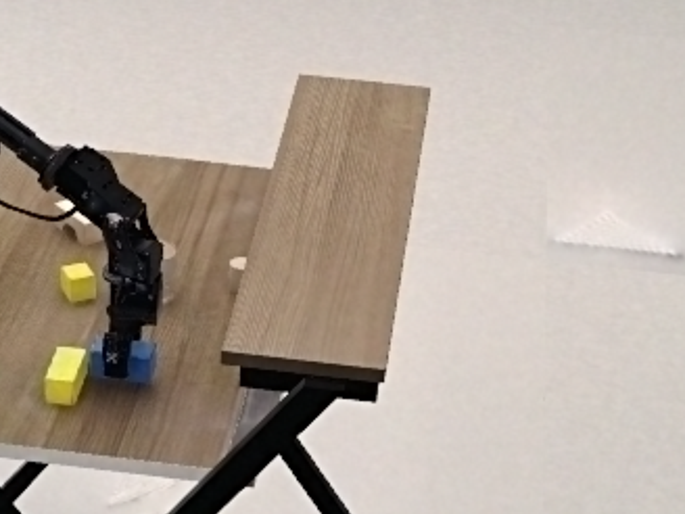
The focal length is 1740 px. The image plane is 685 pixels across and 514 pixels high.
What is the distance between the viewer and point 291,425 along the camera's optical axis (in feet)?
5.10

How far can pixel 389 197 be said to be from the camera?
1833 mm

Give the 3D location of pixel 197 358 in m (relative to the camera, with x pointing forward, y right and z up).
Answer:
(1.776, -0.148, -0.103)

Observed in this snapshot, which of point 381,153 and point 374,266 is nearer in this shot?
point 374,266

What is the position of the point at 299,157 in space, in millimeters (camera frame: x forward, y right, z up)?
(1902, -47, 108)

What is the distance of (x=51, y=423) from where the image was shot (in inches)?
65.30

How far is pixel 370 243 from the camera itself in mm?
1742

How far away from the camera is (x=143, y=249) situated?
1.64m

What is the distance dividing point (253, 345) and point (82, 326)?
0.32 metres

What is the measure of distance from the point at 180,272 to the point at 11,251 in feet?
0.63

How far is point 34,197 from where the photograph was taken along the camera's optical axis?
206.0cm

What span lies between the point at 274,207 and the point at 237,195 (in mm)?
310

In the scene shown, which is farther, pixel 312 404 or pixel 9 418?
pixel 9 418

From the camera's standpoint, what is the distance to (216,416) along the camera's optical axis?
1.69 meters

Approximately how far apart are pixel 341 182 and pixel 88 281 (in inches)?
11.36

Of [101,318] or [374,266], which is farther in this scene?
[101,318]

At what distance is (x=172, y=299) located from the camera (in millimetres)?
1871
